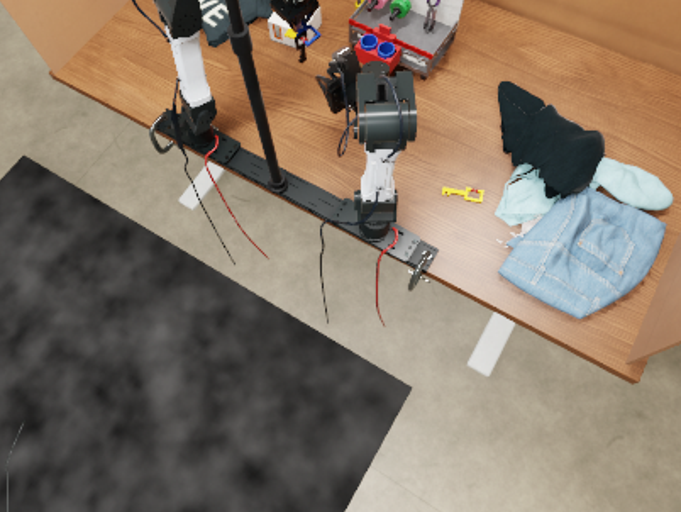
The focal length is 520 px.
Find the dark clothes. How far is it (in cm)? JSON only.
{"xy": [564, 155], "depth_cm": 115.0}
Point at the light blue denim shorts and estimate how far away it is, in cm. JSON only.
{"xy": [610, 255], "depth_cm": 107.2}
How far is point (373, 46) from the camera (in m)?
1.302
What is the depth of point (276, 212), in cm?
208.6
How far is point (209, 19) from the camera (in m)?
1.474
